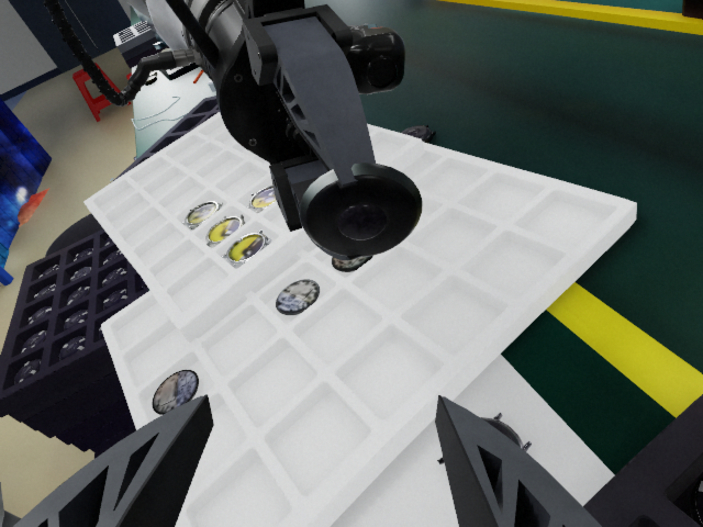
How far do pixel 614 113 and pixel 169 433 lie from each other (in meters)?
0.652

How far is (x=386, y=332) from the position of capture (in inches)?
16.43

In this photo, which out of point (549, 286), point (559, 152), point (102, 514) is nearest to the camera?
point (102, 514)

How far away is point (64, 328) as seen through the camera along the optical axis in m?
0.838

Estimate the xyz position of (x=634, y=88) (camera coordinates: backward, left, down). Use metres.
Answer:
(-0.620, -0.371, -0.230)

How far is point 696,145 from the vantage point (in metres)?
0.502

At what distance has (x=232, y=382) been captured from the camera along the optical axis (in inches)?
17.22

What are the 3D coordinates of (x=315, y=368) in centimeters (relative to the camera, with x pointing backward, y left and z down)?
(-40.8, 3.1, 9.1)

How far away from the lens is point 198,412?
0.119 metres

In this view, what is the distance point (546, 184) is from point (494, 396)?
0.244 m

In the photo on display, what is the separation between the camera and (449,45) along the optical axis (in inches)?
37.55

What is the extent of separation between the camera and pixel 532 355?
383mm

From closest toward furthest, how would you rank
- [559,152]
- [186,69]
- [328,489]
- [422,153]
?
[328,489], [559,152], [422,153], [186,69]

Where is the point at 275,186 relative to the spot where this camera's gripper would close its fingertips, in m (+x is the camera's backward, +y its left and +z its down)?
(-0.133, 0.035, -0.088)

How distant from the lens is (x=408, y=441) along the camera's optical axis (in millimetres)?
351

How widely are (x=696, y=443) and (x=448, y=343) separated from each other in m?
0.179

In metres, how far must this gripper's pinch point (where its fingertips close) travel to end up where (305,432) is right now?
0.271

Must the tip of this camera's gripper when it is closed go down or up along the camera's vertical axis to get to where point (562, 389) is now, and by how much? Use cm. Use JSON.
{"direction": "down", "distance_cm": 4.9}

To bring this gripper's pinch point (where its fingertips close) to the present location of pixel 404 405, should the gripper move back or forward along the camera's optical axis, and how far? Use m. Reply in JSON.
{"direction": "forward", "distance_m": 0.223}

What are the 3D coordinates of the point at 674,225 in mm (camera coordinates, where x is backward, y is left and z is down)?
(-435, -298, -35)

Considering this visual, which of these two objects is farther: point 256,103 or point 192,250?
point 192,250

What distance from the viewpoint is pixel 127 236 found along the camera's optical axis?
2.354 feet

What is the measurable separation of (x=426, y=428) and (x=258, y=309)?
21.7cm

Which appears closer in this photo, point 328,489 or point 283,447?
point 328,489

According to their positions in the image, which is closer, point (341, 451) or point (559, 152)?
point (341, 451)

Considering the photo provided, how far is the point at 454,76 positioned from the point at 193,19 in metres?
0.689

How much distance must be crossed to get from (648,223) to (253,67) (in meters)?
0.404
